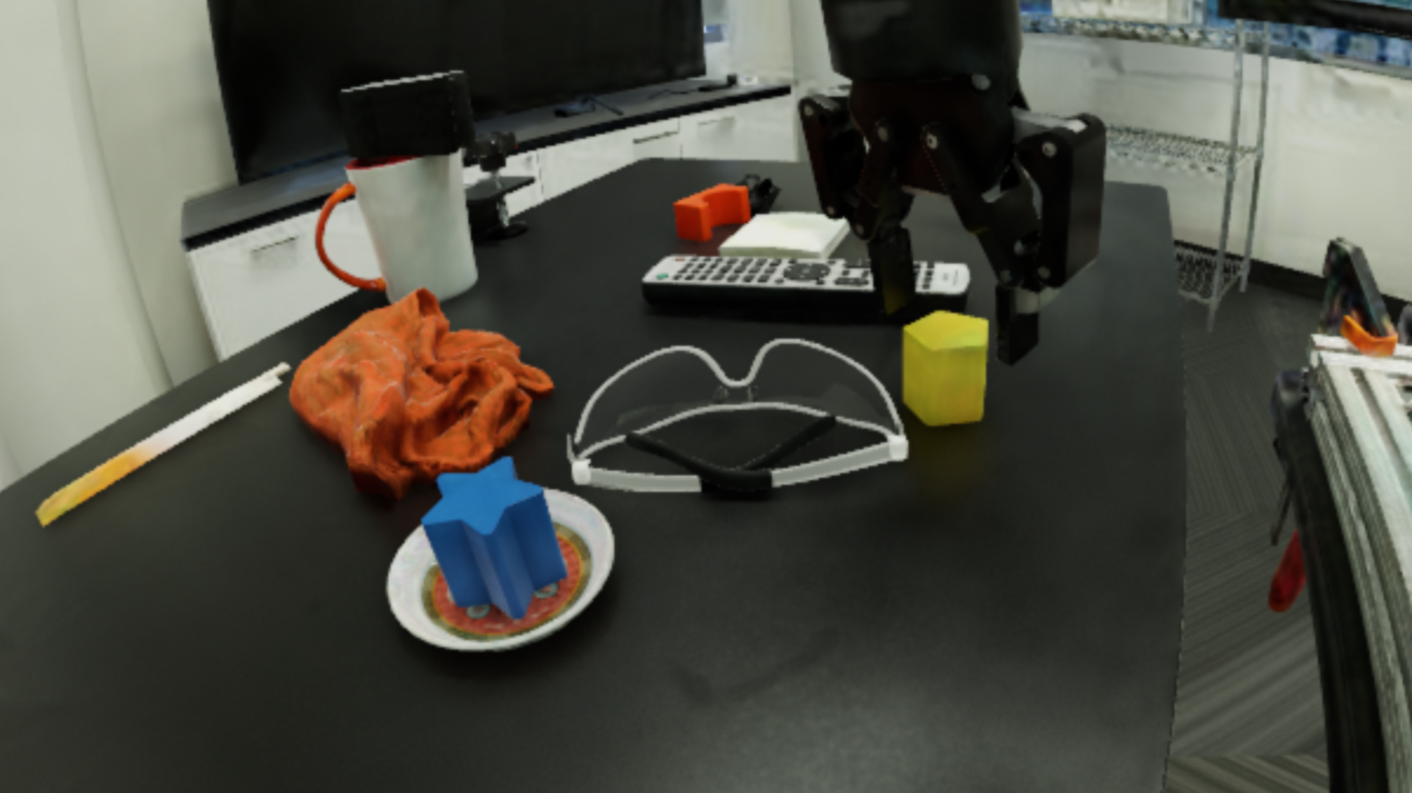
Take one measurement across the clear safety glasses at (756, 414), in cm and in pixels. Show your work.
Real span ≈ 14.0 cm
Edges: (579, 427), (893, 405)
Span in the image = √((893 - 579)² + (427 - 405)²) = 315 px
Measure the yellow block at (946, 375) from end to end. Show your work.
Real span ≈ 5.1 cm
Edges: (946, 313), (946, 422)
Span in the image = 422 - 313 = 109 px
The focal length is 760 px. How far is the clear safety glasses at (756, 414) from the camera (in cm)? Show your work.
Depth = focal length × real span / span in the image = 760 × 14.0 / 315 = 33.8 cm
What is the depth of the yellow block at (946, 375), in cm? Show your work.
Depth = focal length × real span / span in the image = 760 × 5.1 / 109 = 35.6 cm
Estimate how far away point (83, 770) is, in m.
0.153
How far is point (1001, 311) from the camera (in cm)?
29.0
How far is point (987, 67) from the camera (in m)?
0.246
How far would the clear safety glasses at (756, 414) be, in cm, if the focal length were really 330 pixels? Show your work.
Depth = focal length × real span / span in the image = 330 × 14.0 / 315 = 14.7 cm
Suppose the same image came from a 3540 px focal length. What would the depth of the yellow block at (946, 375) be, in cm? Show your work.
Depth = focal length × real span / span in the image = 3540 × 5.1 / 109 = 165.6 cm
